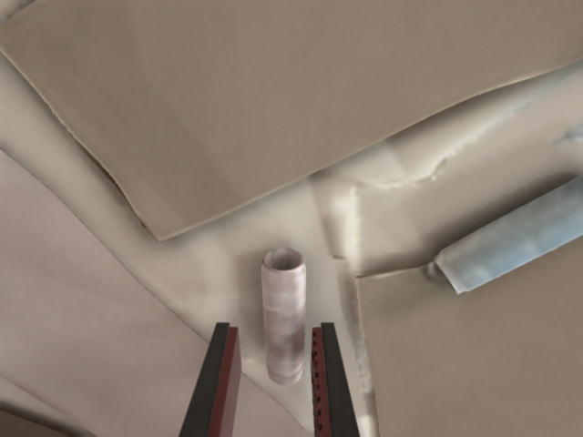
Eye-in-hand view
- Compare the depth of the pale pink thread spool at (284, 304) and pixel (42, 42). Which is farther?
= pale pink thread spool at (284, 304)
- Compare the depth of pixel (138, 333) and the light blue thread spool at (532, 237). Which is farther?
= pixel (138, 333)
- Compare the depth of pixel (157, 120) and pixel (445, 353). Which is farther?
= pixel (445, 353)
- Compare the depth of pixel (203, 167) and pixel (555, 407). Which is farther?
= pixel (555, 407)
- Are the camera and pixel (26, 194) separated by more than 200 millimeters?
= No
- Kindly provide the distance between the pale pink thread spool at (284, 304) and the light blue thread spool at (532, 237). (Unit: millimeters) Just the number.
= 79
